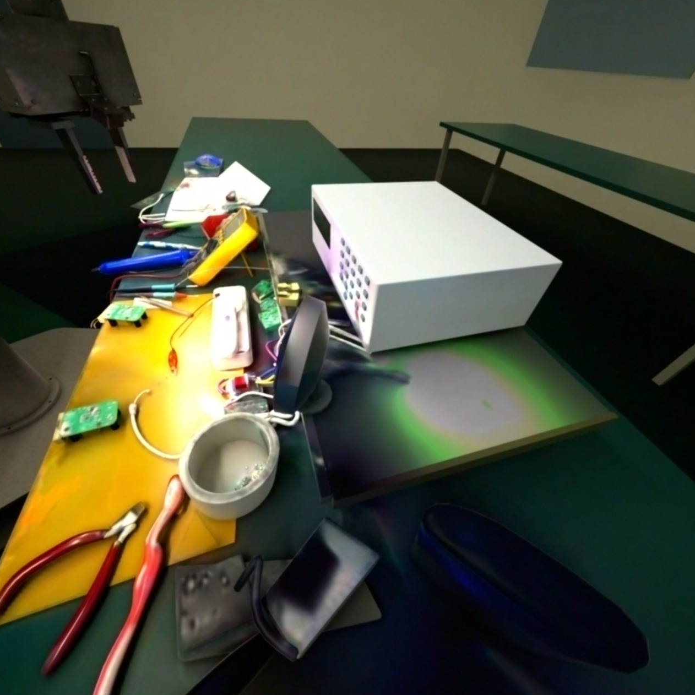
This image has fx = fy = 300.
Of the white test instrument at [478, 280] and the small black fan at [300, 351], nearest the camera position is the small black fan.
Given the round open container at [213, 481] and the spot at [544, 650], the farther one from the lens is the round open container at [213, 481].
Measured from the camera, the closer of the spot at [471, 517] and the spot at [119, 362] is the spot at [471, 517].
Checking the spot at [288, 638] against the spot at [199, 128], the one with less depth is the spot at [288, 638].
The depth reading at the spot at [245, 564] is thirty centimetres.
